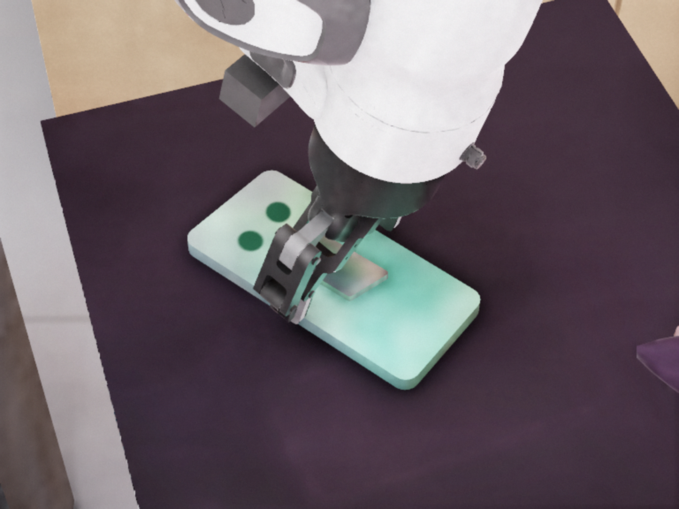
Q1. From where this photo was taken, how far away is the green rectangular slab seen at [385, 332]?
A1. 85.1cm.

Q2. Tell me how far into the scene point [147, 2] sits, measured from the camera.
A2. The depth is 133.2cm.

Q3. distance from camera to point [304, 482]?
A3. I'd say 80.2cm.

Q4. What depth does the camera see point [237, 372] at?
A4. The depth is 84.8cm.

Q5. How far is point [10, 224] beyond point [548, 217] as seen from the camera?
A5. 59.7cm.

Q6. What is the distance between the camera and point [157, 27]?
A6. Its depth is about 135.7cm.

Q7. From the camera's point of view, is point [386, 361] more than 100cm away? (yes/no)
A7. no

